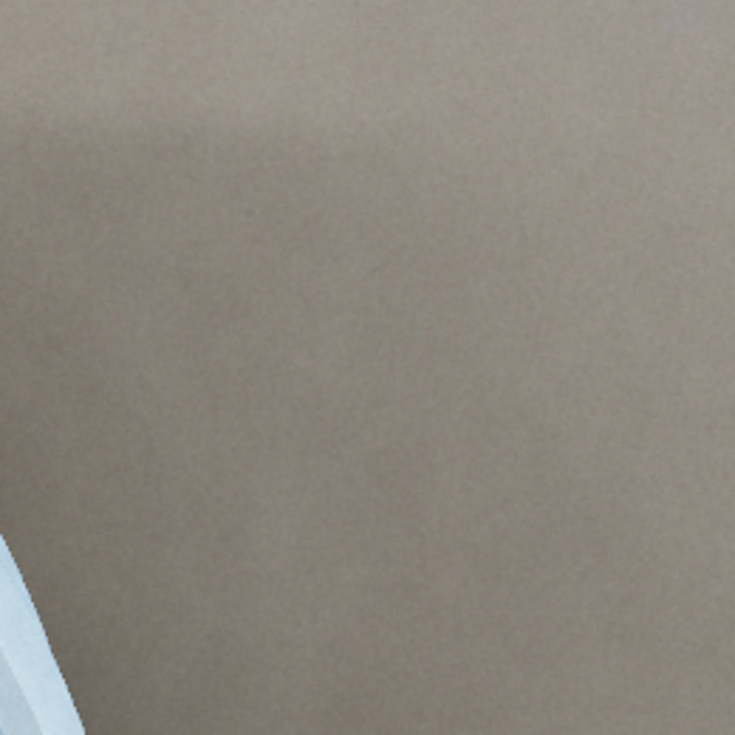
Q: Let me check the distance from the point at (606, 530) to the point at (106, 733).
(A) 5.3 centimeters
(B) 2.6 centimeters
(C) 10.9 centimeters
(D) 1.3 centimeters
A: A
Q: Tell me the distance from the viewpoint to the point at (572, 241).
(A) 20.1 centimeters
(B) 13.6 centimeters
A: A
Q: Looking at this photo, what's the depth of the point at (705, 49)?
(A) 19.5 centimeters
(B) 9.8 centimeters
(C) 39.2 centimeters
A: A
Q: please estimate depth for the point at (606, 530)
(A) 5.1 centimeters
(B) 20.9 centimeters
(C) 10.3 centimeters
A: B
